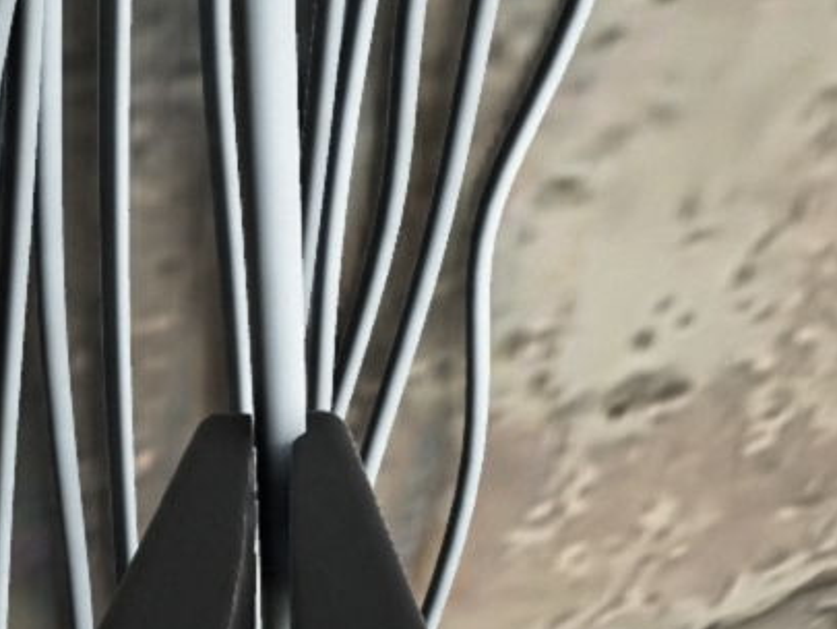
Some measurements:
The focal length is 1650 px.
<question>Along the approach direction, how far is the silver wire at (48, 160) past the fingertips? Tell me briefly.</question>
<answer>0.063 meters or so.</answer>
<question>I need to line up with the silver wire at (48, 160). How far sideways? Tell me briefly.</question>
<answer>Should be 0.026 meters to the left.</answer>
